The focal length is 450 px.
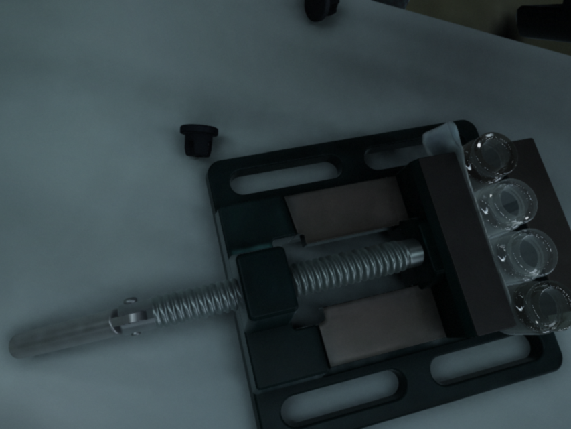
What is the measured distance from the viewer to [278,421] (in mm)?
191

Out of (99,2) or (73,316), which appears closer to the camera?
(73,316)

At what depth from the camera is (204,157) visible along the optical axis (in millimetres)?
224

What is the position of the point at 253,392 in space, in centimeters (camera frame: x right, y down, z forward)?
(-1.4, 7.7, 19.2)

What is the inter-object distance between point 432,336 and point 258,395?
79 millimetres

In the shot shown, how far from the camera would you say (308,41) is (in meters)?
0.258

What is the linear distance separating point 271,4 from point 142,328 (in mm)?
196

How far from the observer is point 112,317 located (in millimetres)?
168

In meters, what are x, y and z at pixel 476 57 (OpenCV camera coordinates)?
(0.115, -0.094, 0.275)

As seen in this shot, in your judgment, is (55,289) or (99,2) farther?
(99,2)

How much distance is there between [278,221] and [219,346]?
0.063 m

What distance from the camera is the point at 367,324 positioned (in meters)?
0.192

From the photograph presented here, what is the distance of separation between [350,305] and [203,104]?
0.419 feet

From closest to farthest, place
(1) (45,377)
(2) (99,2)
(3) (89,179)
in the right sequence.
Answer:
(1) (45,377), (3) (89,179), (2) (99,2)

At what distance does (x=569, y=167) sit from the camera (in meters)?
0.264

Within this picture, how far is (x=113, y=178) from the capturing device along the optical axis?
0.710 feet

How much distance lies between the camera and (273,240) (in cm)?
20.0

